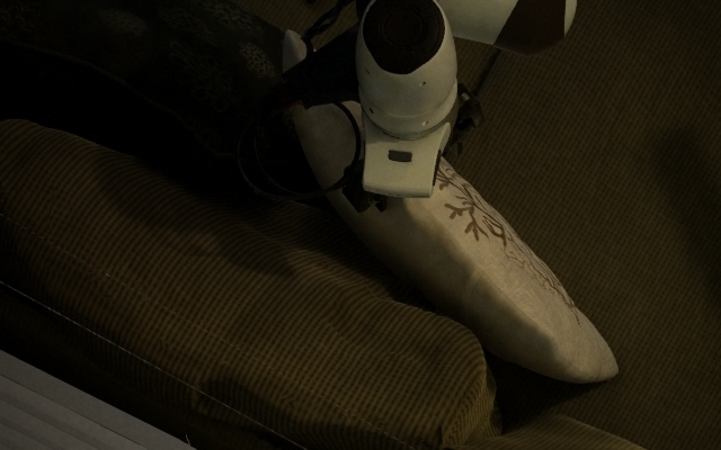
Note to self: check how much farther the spot at pixel x=296, y=140 is from the camera than the spot at pixel x=375, y=393. (in m) No need to be exact.
0.4 metres
Along the viewing direction, how far away is the spot at pixel x=327, y=271 in m? No need to be exact.
2.3 metres
Along the viewing direction, how far away is the spot at pixel x=65, y=270 in m? No need to be exact.
2.2 metres
Tell me if the spot at pixel x=370, y=227 is beyond 4 metres from the camera.
No
how far the spot at pixel x=375, y=393 from the spot at pixel x=705, y=374
(in m) No need to be exact.
0.6 metres
If you stretched a string from the spot at pixel x=296, y=140 straight to the spot at pixel x=327, y=271, how long would it be in m? No need to be exact.
0.3 metres
Say whether the spot at pixel x=592, y=312 is located less than 4 metres from the camera that shot this.
Yes
Work out how far the spot at pixel x=705, y=374 is from the camera's viewpoint. (in m) No need to be exact.
2.6 metres
